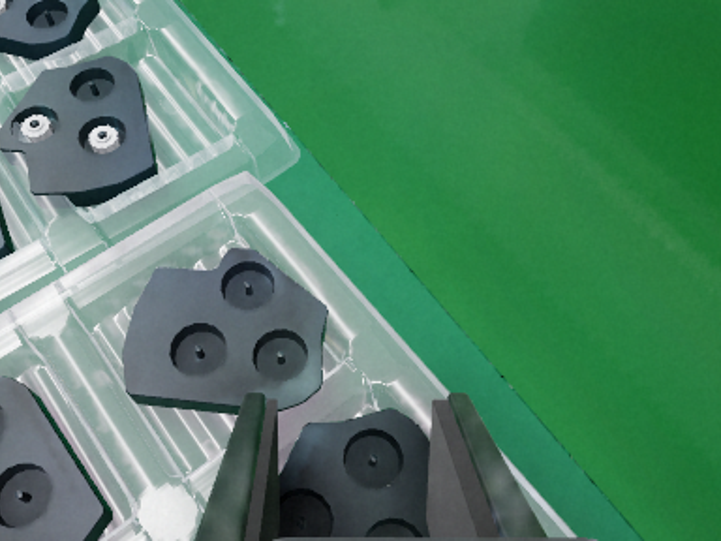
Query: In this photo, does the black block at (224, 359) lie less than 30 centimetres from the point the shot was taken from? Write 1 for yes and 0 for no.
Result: 1
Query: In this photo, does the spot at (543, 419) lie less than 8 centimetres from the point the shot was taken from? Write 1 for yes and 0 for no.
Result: 0
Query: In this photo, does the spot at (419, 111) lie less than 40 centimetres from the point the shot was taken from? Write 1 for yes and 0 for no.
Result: 1
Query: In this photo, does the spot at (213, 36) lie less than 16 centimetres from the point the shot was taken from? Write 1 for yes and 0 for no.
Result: 0
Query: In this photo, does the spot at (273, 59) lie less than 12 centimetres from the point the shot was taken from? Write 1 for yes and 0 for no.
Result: 0
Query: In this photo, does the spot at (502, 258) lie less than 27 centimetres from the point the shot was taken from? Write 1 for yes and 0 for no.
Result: 1
